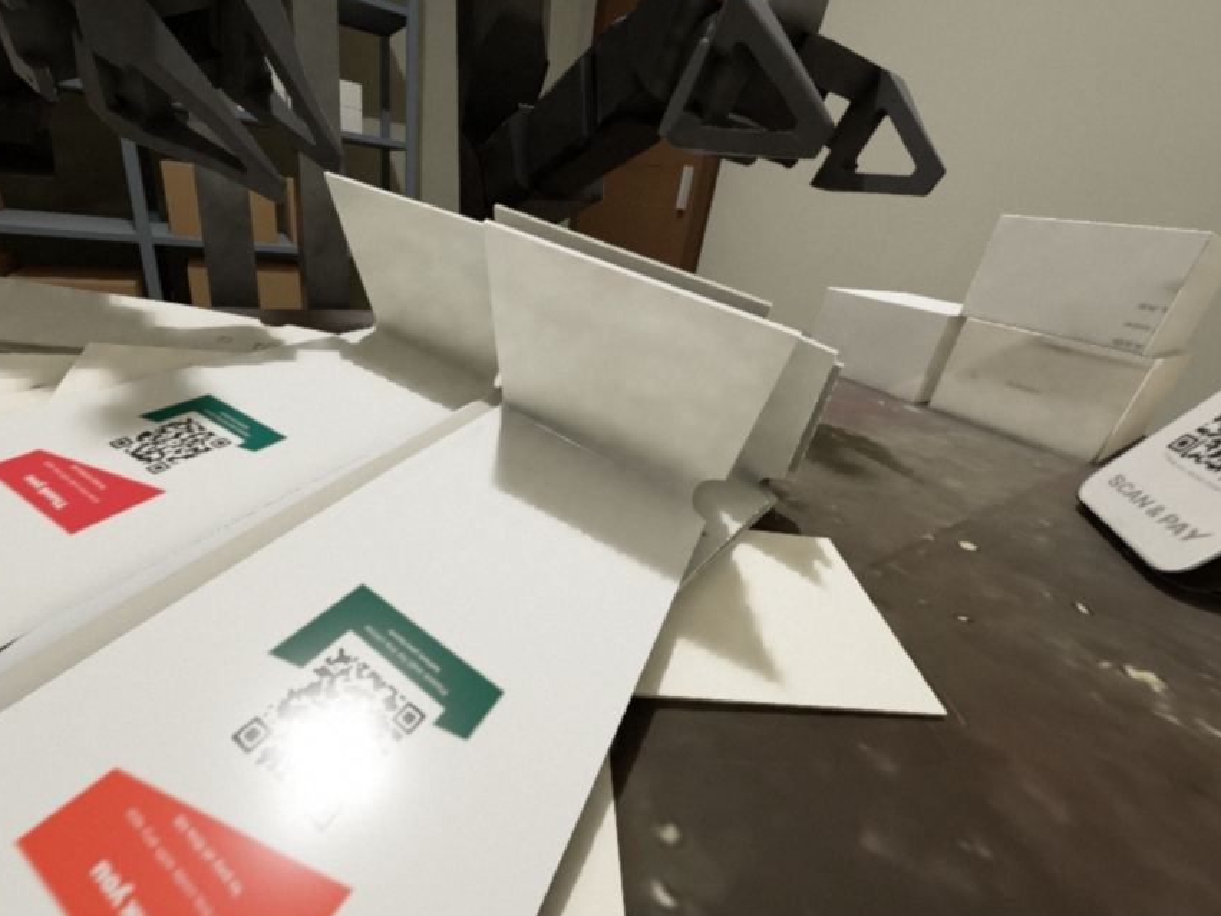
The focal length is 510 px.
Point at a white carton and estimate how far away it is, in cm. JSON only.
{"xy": [1035, 277], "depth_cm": 41.4}
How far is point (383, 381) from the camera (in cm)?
25.0
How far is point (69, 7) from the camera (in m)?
0.204
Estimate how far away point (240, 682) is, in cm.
10.6
